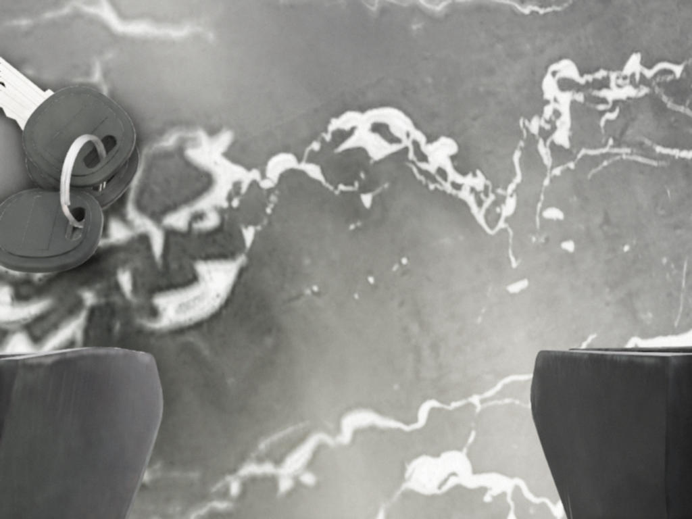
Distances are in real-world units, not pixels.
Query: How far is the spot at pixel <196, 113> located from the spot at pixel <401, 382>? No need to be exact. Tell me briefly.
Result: Estimated: 4 inches.
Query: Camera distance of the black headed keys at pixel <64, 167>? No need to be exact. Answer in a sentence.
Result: The depth is 6 inches.
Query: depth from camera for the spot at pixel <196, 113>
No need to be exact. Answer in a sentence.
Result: The camera is 7 inches from the spot at pixel <196, 113>.
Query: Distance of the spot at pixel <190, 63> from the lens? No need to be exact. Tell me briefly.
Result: Roughly 8 inches.
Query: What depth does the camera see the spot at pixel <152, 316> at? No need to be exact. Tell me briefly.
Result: 7 inches from the camera.
